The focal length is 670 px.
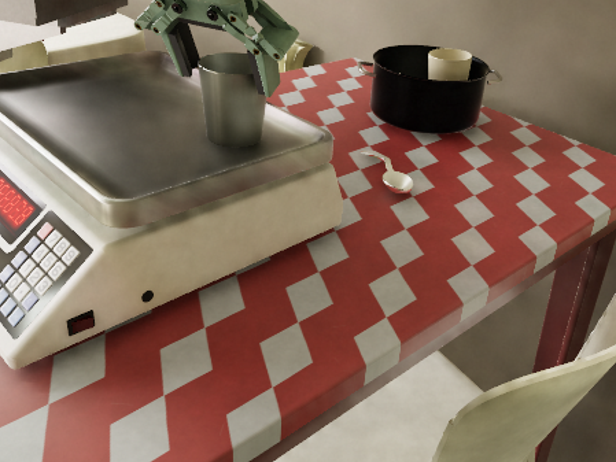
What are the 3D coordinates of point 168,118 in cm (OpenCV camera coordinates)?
(-14.4, -11.6, 70.0)

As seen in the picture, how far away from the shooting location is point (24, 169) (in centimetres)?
62.4

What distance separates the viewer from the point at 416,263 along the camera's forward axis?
68.1 centimetres

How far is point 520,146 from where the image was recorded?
3.140 ft

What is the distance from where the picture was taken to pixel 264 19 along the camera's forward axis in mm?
570

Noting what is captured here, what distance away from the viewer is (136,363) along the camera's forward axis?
540mm

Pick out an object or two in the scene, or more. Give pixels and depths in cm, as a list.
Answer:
- black cooking pot (401, 96): 95.1 cm
- steel cup (238, 106): 62.3 cm
- weighing scale tray (125, 135): 65.9 cm

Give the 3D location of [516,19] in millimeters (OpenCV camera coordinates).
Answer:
(346, -351, 1091)

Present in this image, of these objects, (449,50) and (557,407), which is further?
(449,50)

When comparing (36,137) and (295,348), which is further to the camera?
(36,137)

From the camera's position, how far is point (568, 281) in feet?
3.41

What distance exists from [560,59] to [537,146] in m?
0.19

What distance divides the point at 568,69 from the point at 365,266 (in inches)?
23.60

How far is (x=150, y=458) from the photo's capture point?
0.46 metres

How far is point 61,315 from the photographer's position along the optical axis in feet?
1.70

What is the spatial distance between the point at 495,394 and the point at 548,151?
0.49 meters

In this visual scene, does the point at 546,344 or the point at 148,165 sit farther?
the point at 546,344

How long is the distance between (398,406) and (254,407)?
1.700 ft
